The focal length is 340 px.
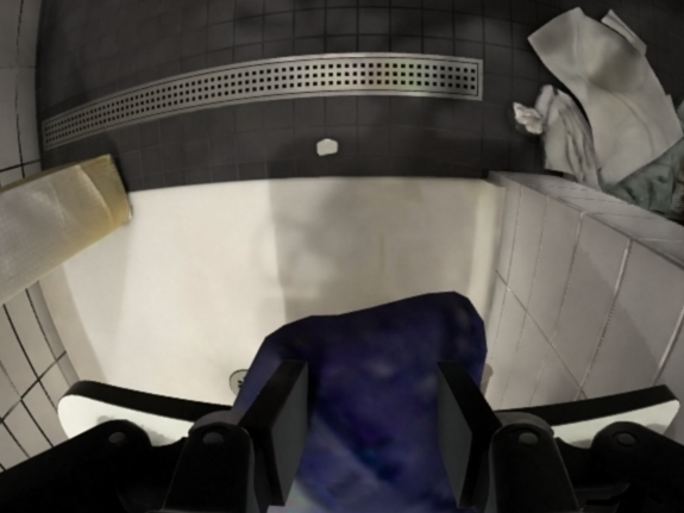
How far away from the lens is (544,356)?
327mm

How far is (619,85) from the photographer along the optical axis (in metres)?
0.436

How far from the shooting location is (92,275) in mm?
662

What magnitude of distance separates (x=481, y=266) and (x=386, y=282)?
17.3 centimetres

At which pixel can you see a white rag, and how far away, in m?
(568,145), 0.456 m

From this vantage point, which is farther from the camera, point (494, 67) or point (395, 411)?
point (494, 67)

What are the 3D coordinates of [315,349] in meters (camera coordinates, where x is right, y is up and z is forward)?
(-0.008, -0.027, 0.096)

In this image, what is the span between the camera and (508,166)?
1.712 ft

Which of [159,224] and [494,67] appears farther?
[159,224]

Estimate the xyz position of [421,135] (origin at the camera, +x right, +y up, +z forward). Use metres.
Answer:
(0.125, 0.197, 0.519)

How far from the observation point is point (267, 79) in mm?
502

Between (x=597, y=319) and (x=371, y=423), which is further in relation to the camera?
(x=597, y=319)

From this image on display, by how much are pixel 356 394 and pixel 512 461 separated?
5.1 cm

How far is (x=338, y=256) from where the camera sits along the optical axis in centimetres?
60.4

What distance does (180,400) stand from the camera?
0.129 metres

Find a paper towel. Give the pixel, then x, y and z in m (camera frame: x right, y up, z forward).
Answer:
(588,44), at (0.428, 0.394, 0.421)

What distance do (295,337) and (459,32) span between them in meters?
0.556

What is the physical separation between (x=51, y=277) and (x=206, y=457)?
886mm

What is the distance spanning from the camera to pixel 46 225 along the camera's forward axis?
1.261 feet
